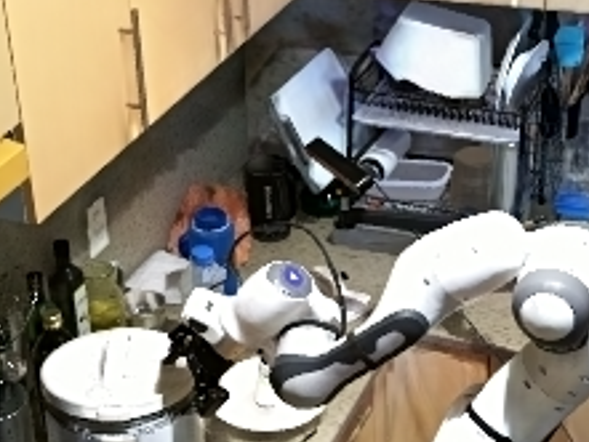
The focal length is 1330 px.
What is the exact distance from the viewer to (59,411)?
7.104 feet

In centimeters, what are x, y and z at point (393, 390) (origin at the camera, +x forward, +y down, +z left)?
(285.8, 36.3, -21.1)

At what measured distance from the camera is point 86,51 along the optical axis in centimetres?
201.3

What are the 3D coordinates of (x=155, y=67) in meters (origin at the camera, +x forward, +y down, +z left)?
(2.238, -0.259, 0.235)

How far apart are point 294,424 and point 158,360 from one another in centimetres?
33.0

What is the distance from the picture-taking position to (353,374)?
1.883 meters

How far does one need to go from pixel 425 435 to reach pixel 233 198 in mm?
686

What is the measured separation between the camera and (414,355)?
279.3 cm

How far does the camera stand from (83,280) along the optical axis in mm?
2594

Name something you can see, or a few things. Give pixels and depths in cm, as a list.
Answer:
- dish rack (438, 115): 300.5 cm

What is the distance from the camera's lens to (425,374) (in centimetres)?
280.5

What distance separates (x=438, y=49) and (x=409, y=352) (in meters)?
0.661

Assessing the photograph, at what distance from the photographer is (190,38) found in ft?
7.696

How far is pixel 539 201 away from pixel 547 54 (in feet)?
1.185

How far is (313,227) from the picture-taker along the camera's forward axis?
3119 millimetres
